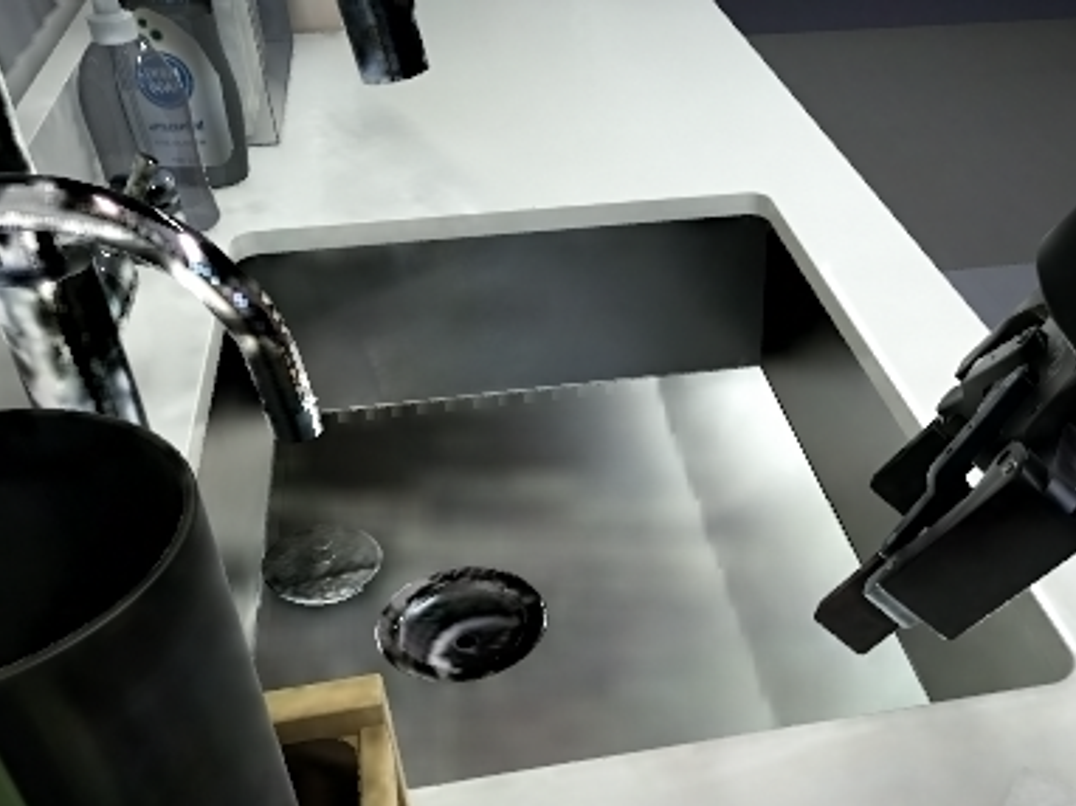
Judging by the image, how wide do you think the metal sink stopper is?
8.0 centimetres

